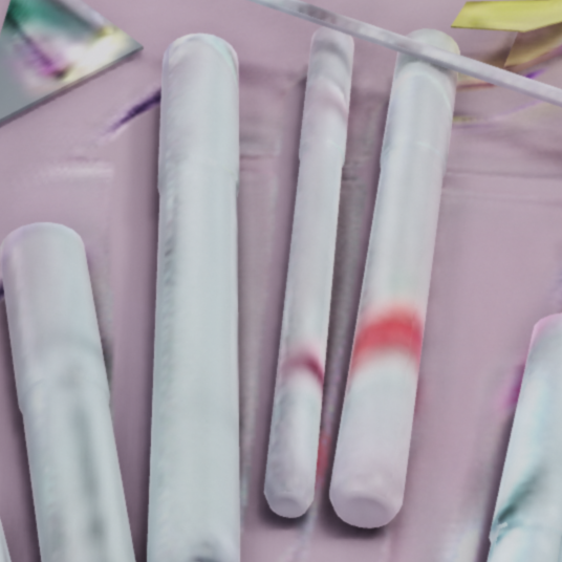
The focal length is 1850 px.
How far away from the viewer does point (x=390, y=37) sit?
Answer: Around 39.9 cm
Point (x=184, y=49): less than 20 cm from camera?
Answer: No
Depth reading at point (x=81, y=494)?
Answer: Around 32.9 cm
